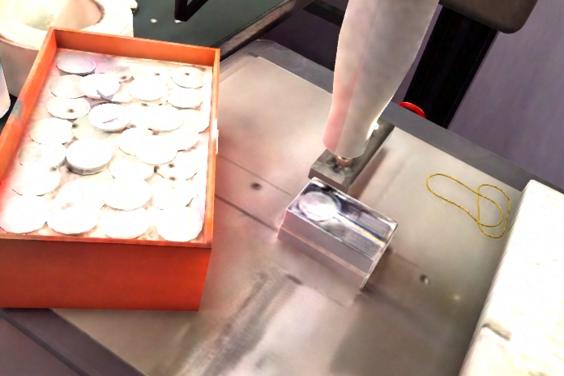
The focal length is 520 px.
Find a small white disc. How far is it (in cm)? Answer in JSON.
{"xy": [160, 114], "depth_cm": 35.1}
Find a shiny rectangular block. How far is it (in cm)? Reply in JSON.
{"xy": [318, 234], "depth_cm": 35.8}
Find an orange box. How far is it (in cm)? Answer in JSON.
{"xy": [92, 266], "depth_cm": 27.6}
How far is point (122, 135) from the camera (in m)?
0.33
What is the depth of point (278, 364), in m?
0.31
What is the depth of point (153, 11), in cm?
61.2
